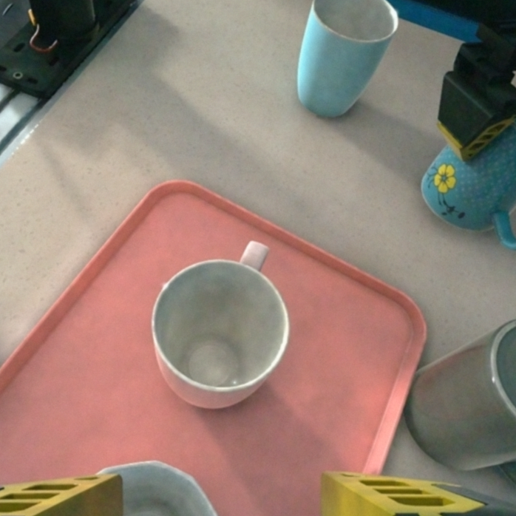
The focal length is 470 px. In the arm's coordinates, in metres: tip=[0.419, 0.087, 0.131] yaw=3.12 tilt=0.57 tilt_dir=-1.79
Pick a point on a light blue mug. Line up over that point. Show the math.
Light blue mug: at (352, 51)
Where the gripper would land: (200, 499)
Offset right in the image ≈ 0.125 m
Offset up in the image ≈ 0.363 m
Image right, in the arm's axes = (cos(yaw), sin(yaw)) = (cos(3.12), sin(3.12)) = (-1.000, 0.022)
Image up, in the arm's axes = (-sin(yaw), cos(yaw)) = (-0.022, -1.000)
Move = offset right × image right + offset up × image up = 0.125 × (-1.000, 0.022) + 0.363 × (-0.022, -1.000) = (-0.133, -0.360) m
New position = tip + move = (0.419, 0.087) + (-0.133, -0.360) = (0.286, -0.273) m
Distance to move = √((-0.133)² + (-0.360)²) = 0.384 m
Lined up to begin with (within 0.02 m)? 0.384 ≥ 0.02, so no
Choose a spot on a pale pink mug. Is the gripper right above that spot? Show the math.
Pale pink mug: at (218, 350)
Where the gripper would land: (200, 499)
Offset right in the image ≈ 0.016 m
Offset up in the image ≈ 0.105 m
Image right, in the arm's axes = (cos(yaw), sin(yaw)) = (cos(3.12), sin(3.12)) = (-1.000, 0.022)
Image up, in the arm's axes = (-sin(yaw), cos(yaw)) = (-0.022, -1.000)
Move = offset right × image right + offset up × image up = 0.016 × (-1.000, 0.022) + 0.105 × (-0.022, -1.000) = (-0.018, -0.105) m
New position = tip + move = (0.419, 0.087) + (-0.018, -0.105) = (0.401, -0.018) m
Distance to move = √((-0.018)² + (-0.105)²) = 0.107 m
Lined up (within 0.02 m)? 0.107 ≥ 0.02, so no
